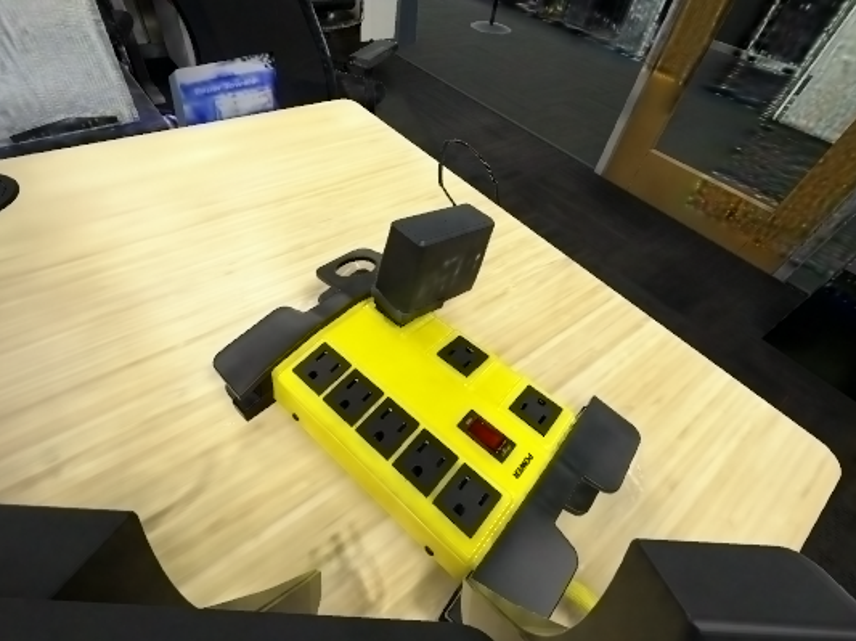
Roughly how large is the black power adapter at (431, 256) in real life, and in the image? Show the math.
Real size ≈ 7.9 cm
Edges: (410, 321), (448, 207)
Size in the image = √((448 - 410)² + (321 - 207)²) = 120 px
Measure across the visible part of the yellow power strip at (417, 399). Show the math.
Real size ≈ 21.6 cm
Edges: (319, 296), (577, 568)
Size in the image = √((577 - 319)² + (568 - 296)²) = 375 px
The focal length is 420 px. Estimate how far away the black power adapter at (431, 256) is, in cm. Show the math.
Distance = focal length · real size / size in the image = 420 · 7.9 / 120 = 27.6 cm
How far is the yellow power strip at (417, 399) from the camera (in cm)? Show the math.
Distance = focal length · real size / size in the image = 420 · 21.6 / 375 = 24.2 cm
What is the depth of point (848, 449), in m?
1.295
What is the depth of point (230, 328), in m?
0.325
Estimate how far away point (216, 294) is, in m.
0.346
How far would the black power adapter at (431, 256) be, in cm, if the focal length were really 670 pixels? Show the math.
Distance = focal length · real size / size in the image = 670 · 7.9 / 120 = 44.1 cm
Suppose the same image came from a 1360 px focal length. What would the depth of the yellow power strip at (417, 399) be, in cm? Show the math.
Distance = focal length · real size / size in the image = 1360 · 21.6 / 375 = 78.3 cm
